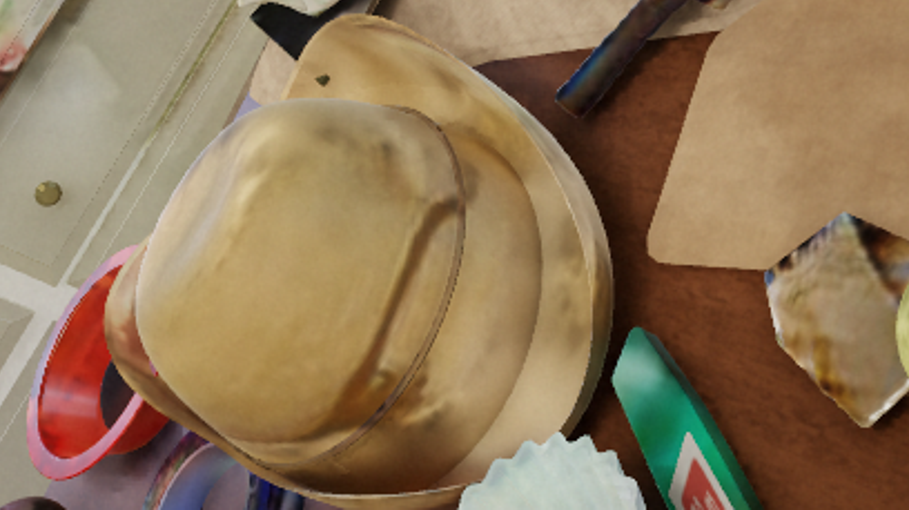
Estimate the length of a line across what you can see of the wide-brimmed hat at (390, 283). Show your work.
True size ≈ 22.6 cm
Edges: (260, 477), (515, 100)
Size in the image = √((515 − 260)² + (477 − 100)²) = 455 px
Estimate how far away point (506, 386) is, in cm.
68.3
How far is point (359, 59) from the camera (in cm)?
85.8
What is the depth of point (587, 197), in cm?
66.7
